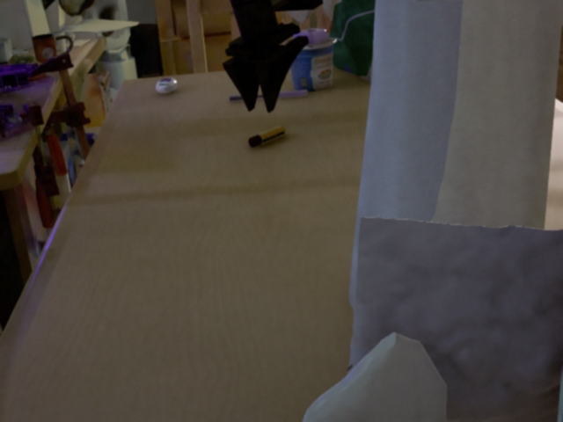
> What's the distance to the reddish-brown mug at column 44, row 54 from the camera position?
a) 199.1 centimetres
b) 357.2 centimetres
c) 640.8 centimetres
a
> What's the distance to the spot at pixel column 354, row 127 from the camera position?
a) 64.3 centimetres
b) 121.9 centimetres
b
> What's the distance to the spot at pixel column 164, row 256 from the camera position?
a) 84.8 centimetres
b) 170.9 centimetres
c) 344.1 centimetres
a
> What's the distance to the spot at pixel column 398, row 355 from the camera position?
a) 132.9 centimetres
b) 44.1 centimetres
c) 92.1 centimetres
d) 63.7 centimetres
b
